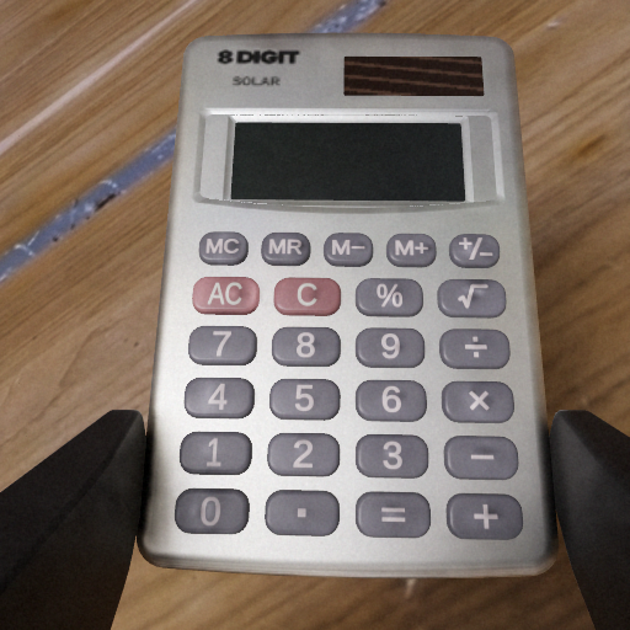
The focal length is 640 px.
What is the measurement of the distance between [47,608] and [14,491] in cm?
1.3

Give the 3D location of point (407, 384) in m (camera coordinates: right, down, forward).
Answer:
(0.013, 0.010, 0.090)

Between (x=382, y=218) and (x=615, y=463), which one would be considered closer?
(x=615, y=463)

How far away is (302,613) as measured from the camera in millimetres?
183

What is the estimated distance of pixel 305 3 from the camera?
1.025 feet

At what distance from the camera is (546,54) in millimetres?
234

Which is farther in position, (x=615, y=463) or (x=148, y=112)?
(x=148, y=112)

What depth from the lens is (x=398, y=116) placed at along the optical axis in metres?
0.10

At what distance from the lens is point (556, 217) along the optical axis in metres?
0.20

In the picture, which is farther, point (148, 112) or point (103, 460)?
point (148, 112)

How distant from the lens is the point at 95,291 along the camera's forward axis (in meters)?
0.28

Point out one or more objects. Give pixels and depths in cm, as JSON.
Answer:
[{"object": "calculator", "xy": [396, 315], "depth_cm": 9.4}]

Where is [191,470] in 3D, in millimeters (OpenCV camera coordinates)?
(-17, 21, 87)

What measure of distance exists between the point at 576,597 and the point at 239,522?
11.1 centimetres

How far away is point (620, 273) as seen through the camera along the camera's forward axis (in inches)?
7.35

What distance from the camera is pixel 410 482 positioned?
0.09 metres

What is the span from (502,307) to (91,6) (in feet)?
1.35

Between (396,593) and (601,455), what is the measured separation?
117 millimetres
